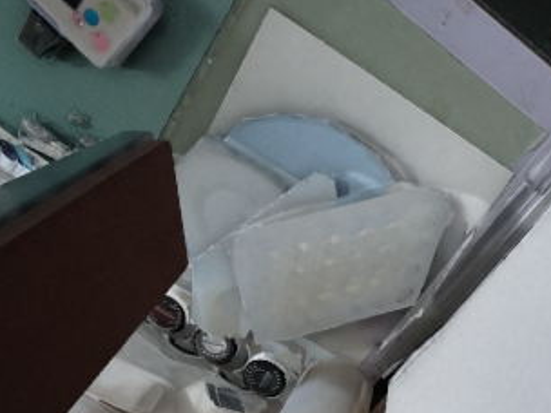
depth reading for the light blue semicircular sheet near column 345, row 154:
13.4 inches
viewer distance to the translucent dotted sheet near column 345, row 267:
13.6 inches
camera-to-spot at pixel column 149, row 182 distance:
3.5 inches
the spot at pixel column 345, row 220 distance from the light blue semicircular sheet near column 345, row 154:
1.3 inches
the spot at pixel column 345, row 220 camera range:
13.4 inches
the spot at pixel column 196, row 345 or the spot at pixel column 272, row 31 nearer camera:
The spot at pixel column 272, row 31
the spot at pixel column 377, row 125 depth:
13.3 inches
